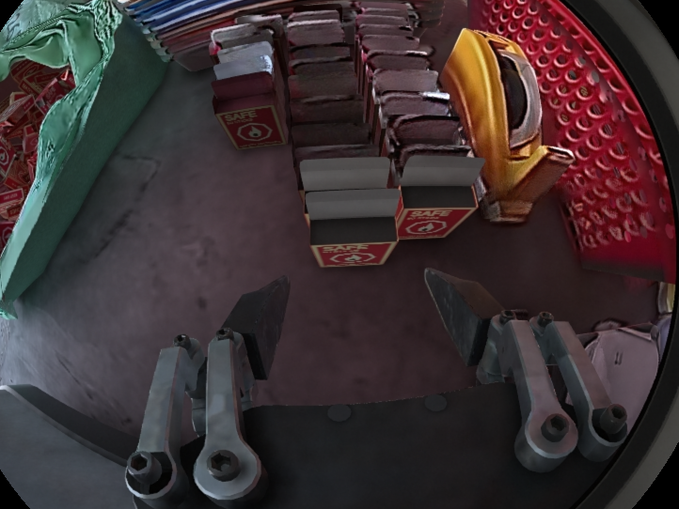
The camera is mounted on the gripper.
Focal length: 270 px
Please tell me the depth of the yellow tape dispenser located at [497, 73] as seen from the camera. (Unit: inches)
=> Roughly 7.0 inches.
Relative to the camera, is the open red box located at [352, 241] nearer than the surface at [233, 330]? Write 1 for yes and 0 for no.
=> 0
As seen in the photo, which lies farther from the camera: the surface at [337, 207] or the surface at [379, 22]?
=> I think the surface at [379, 22].
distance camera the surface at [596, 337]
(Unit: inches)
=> 7.7 inches.
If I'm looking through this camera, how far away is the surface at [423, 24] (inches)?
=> Maybe 10.5 inches.
